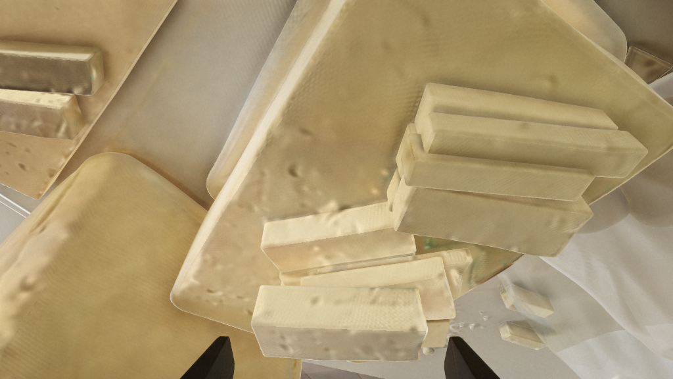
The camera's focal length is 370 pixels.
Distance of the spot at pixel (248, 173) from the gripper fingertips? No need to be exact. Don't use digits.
six centimetres
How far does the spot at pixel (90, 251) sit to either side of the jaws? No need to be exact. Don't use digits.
eleven centimetres to the left
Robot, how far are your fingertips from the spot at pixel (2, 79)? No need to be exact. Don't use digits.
seventeen centimetres
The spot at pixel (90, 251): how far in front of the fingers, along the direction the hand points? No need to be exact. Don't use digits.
six centimetres
